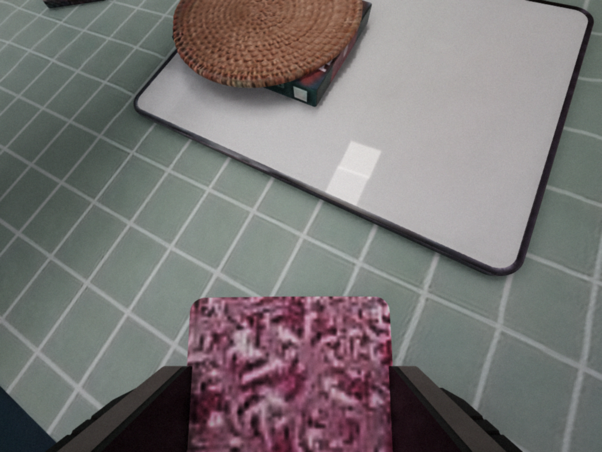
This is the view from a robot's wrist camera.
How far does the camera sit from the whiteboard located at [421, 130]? 158 millimetres from the camera.
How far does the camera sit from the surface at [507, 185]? 141 millimetres from the camera.
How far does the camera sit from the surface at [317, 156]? 160 millimetres from the camera.
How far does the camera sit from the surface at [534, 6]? 182 millimetres from the camera.
